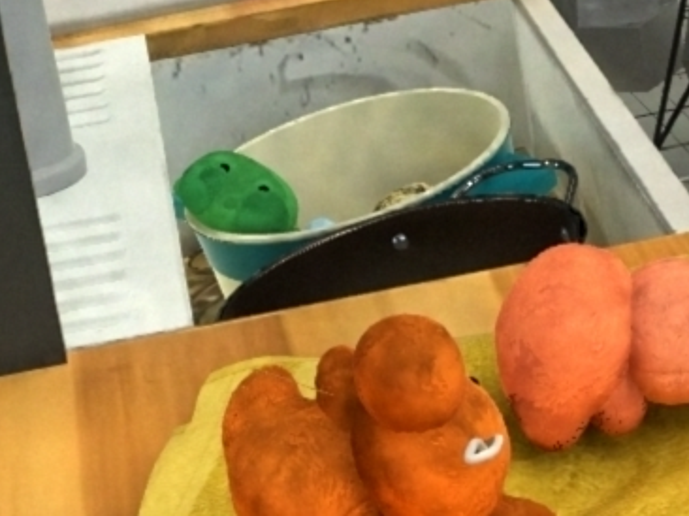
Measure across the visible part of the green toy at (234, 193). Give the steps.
True size ~ 4.2 cm
Opposite edges: (175, 193), (293, 193)
Apparent size = 293 - 175 = 118 px
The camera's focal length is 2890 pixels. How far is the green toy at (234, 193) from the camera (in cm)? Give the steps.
Distance from the camera = focal length * true size / apparent size = 2890 * 4.2 / 118 = 102.9 cm
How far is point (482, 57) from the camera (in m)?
1.168
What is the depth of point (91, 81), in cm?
110.3
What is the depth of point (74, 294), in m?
0.875
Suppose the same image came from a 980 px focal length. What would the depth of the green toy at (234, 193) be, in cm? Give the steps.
Distance from the camera = focal length * true size / apparent size = 980 * 4.2 / 118 = 34.9 cm
